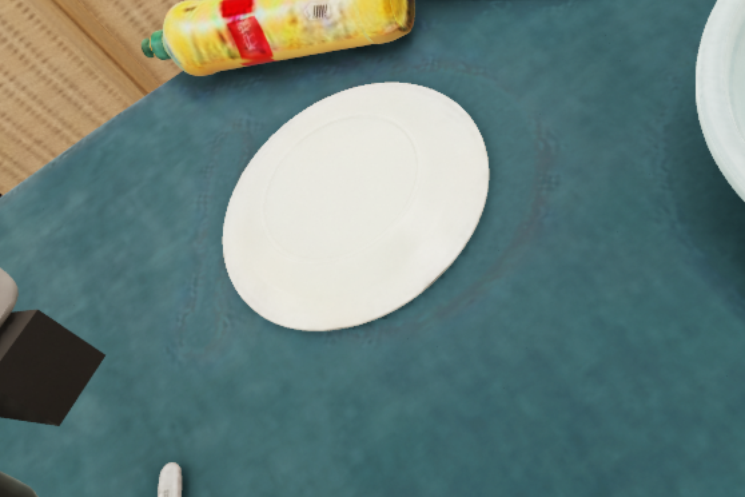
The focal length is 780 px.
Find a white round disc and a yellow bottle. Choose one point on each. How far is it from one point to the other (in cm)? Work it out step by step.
White round disc: at (394, 221), depth: about 51.2 cm
Yellow bottle: at (203, 50), depth: about 63.8 cm
Difference across the image: about 21.9 cm
Depth difference = 63.8 - 51.2 = 12.6 cm
Total distance = sqrt(difference across the image^2 + depth difference^2) = sqrt(21.9^2 + 12.6^2) = 25.3 cm
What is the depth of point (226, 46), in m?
0.63
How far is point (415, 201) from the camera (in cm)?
51.5
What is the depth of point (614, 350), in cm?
43.7
